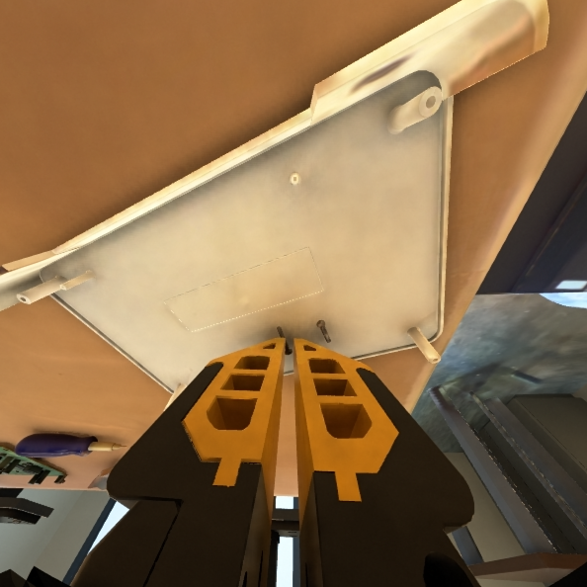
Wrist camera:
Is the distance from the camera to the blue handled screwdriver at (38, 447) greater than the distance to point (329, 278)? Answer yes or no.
Yes.
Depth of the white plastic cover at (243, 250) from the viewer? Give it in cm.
Looks like 7.5 centimetres.
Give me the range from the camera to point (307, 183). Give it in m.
Maybe 0.063 metres.
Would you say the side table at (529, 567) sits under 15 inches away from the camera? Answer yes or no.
No.
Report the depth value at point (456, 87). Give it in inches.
Maybe 1.9 inches.
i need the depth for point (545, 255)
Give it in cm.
Maybe 48.7 centimetres.
